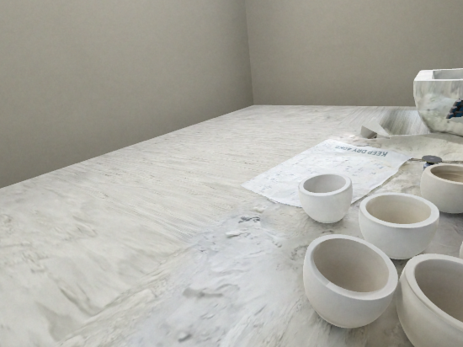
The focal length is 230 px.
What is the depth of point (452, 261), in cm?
55.2
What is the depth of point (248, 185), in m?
1.372
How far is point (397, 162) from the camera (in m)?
1.431
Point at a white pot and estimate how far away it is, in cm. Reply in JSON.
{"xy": [360, 293], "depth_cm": 50.4}
